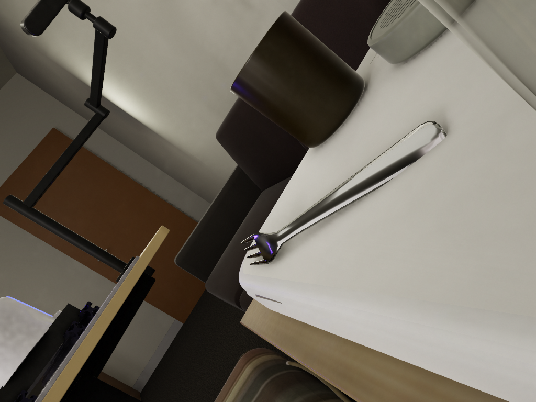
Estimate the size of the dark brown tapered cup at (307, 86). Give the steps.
True span: about 9.9 cm
Edges: (254, 48), (348, 116)
Apparent span = sqrt((348 - 254)^2 + (116 - 48)^2) = 116 px
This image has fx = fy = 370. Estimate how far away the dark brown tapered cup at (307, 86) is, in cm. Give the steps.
Depth = focal length * true span / apparent span = 370 * 9.9 / 116 = 31.6 cm
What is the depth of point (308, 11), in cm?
86.4
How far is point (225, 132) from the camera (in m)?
1.697
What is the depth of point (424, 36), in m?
0.255
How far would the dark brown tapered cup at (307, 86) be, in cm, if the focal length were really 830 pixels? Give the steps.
Depth = focal length * true span / apparent span = 830 * 9.9 / 116 = 70.8 cm
